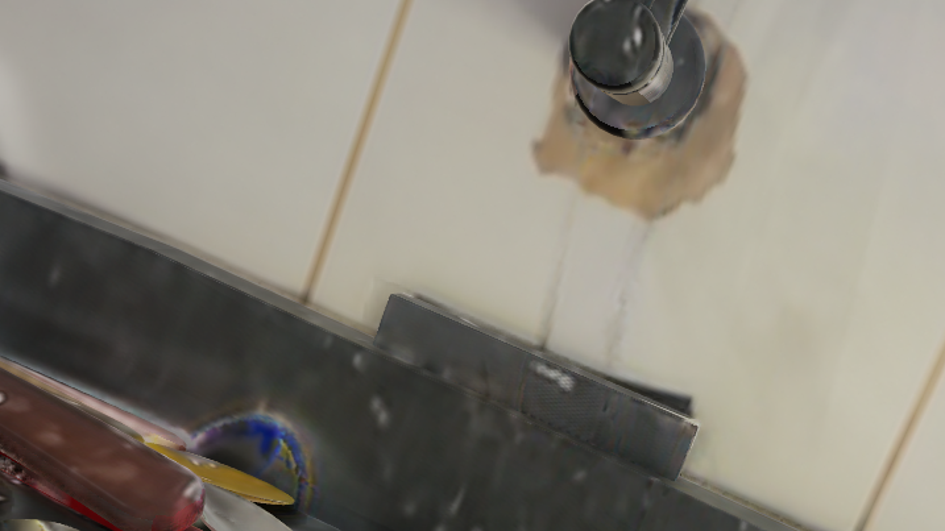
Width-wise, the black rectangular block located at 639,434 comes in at 2.6 cm.
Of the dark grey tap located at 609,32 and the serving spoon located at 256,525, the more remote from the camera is the serving spoon.
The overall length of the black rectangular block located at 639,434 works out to 13.4 cm.
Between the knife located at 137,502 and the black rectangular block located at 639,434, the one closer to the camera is the knife.
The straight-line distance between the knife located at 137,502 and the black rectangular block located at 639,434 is 18.0 cm.
